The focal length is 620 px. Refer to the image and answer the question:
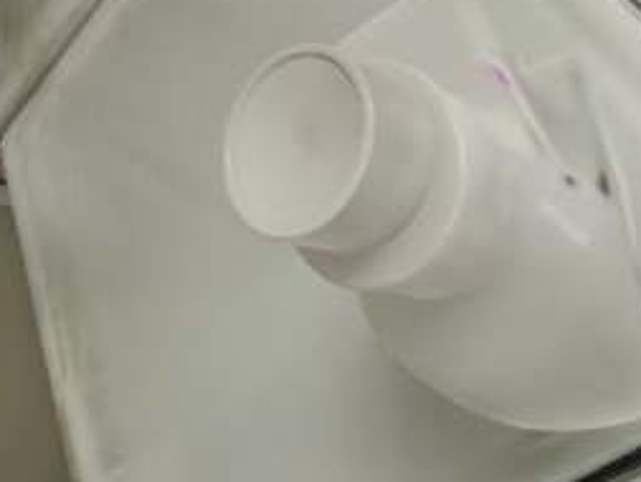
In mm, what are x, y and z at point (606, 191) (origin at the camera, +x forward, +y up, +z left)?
(166, 14, -78)

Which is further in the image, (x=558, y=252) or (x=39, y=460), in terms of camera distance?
(x=39, y=460)

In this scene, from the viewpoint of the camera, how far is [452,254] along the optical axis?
0.488 ft

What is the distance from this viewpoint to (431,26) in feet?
0.627

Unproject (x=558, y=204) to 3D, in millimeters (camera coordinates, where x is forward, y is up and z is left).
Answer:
(163, 11, -63)

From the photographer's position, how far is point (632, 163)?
0.196 m

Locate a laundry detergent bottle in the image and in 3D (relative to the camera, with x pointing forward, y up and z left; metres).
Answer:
(545,178), at (0.162, 0.017, -0.060)

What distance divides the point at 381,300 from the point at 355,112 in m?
0.082

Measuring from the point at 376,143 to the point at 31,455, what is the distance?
0.821 m

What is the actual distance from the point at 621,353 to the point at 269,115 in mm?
122

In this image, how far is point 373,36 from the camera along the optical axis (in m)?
0.213

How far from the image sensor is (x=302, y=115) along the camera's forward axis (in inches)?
5.53

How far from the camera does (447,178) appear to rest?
14.1cm

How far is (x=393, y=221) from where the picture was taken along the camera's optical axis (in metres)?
0.142

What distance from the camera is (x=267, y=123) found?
0.147 m

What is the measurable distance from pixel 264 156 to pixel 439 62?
0.228 feet
